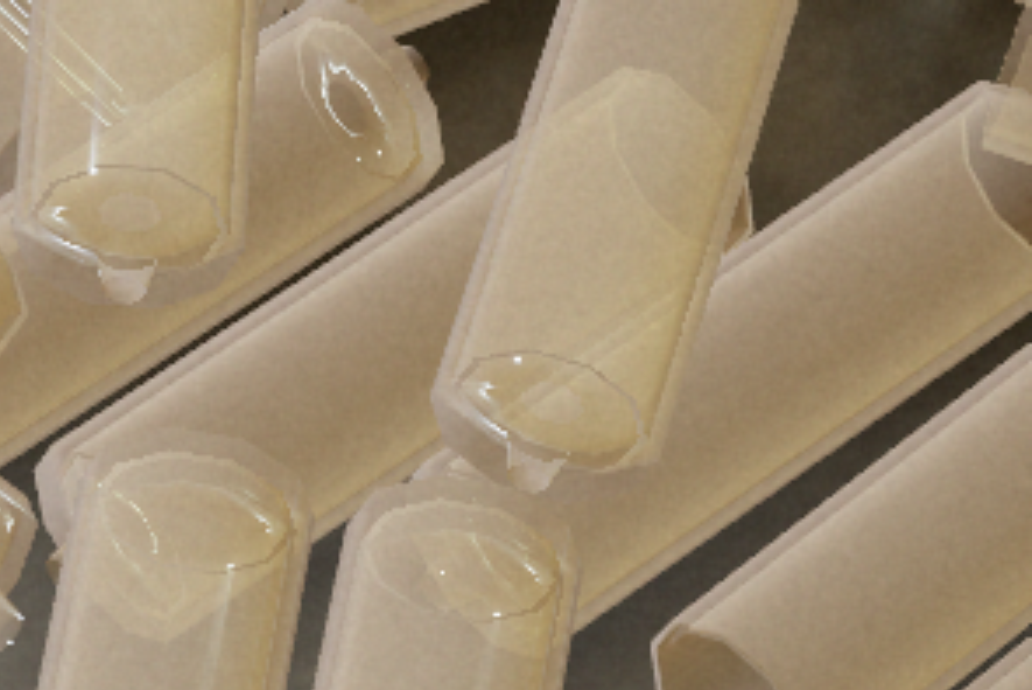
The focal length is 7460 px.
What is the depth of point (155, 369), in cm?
48.4
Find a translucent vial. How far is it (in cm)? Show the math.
Location: (131, 113)
Edge pixels: (18, 142), (251, 157)
Size in the image = √((251 - 18)² + (157 - 142)²) = 233 px
True size ≈ 1.5 cm
Depth = focal length · true size / size in the image = 7460 · 1.5 / 233 = 48.0 cm
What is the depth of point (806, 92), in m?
0.50
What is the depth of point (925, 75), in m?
0.50
